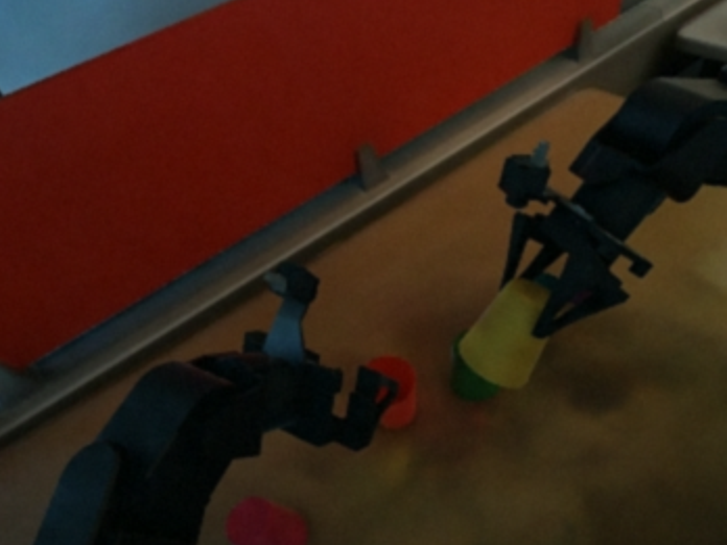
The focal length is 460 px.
> I need to know which is nearer the camera, pixel 199,134 or the yellow plastic cup near 508,362.
It's the yellow plastic cup near 508,362.
> Which sits in front relative to the camera, pixel 19,174 or pixel 297,512?
Going with pixel 297,512.
> When you look at this photo, can you tell me which of the two, pixel 19,520 or pixel 485,172, is positioned farther away from the camera that took it?
Pixel 485,172 is more distant.
> Camera-to-pixel 366,262 range? (Unit: centimetres) Round it.
About 85 cm.
> Where along the depth axis is pixel 86,420, counting from the camera? (Unit: centimetres) Round it.
I'd say 73 cm.
> Distance from the yellow plastic cup near 508,362 to pixel 485,172? (Unit: centimetres) Round it.
roughly 64 cm
